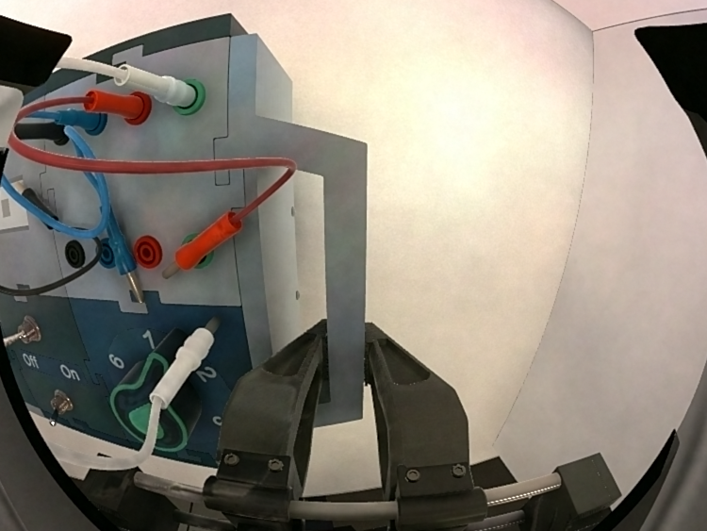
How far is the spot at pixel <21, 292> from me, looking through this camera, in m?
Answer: 0.064m
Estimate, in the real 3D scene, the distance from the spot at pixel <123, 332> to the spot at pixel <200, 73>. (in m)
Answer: 0.116m
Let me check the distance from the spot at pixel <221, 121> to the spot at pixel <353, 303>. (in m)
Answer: 0.080m
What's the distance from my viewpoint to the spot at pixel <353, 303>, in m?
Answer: 0.118m
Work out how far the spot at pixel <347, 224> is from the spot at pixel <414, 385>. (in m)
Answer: 0.056m
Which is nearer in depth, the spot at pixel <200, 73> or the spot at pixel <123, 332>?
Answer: the spot at pixel <200, 73>
